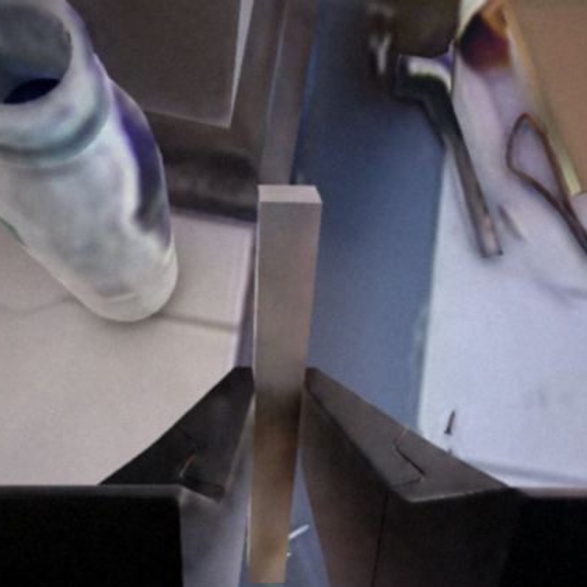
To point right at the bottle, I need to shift five centimetres left and six centimetres up.
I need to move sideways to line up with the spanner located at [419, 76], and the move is twelve centimetres right.
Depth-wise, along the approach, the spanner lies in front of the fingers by twenty-nine centimetres.
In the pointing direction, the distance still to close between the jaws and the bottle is three centimetres.
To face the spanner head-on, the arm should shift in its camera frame up.
